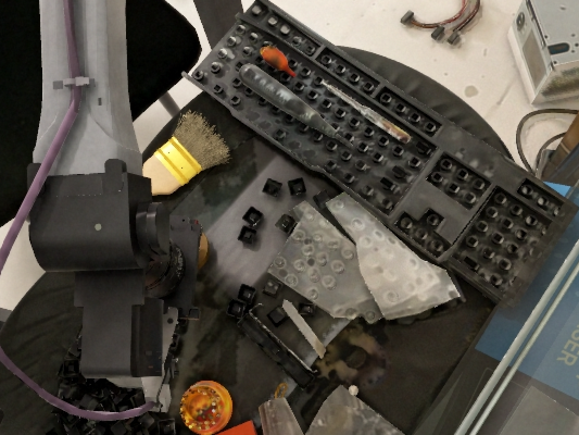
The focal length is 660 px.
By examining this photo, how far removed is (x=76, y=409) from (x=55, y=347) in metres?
0.20

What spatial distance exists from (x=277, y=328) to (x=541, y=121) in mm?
759

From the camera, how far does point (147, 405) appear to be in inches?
21.76

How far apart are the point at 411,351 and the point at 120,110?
0.40m

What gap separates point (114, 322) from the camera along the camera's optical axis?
46.5 cm

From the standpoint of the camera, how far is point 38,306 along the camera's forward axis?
28.31 inches

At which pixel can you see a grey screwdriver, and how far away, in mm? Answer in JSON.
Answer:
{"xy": [314, 121], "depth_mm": 724}

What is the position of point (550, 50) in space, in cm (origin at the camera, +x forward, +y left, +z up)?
(109.7, -42.7, 27.3)

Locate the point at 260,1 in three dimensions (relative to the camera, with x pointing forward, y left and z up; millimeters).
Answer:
(783, 35, 255)

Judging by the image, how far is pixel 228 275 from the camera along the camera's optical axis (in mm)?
713

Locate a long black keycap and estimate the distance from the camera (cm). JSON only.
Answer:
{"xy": [256, 333], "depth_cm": 69.3}

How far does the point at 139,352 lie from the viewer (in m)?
0.48

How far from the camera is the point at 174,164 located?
736 millimetres

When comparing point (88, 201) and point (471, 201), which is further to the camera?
point (471, 201)

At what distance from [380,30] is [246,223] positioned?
0.70 metres

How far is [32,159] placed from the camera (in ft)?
2.66

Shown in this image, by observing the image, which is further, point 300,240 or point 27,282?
point 27,282

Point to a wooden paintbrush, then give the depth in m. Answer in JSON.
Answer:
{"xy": [188, 140], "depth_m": 0.741}

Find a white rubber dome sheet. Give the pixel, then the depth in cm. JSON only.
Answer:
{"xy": [381, 263], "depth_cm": 69.5}

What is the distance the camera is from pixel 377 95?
74.4 cm
